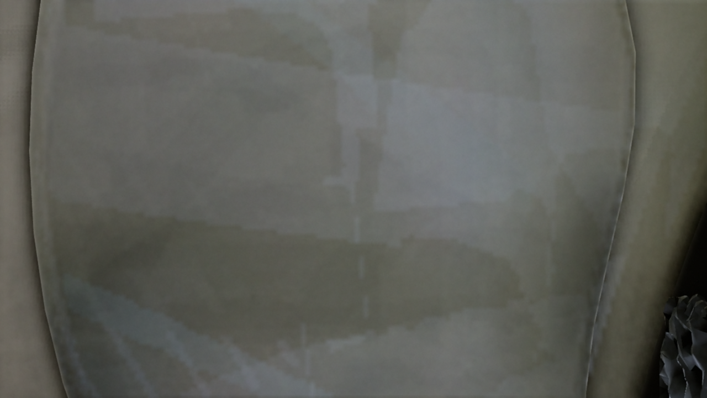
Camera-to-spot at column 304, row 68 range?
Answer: Somewhere near 10.1 cm.
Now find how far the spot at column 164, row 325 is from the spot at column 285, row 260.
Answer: About 1.8 cm apart.
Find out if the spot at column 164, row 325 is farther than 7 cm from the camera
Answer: Yes.
